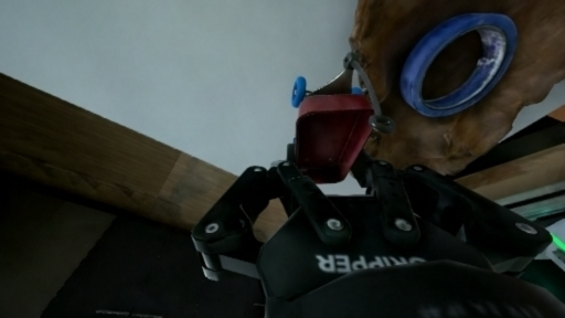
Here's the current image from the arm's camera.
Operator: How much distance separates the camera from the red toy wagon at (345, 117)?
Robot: 13.1 cm
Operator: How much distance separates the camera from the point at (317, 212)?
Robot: 7.5 cm
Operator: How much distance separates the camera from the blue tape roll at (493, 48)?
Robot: 18.6 cm
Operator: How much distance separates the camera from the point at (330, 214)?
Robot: 7.3 cm
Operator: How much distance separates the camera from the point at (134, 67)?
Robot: 21.3 cm
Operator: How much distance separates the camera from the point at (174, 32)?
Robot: 19.3 cm
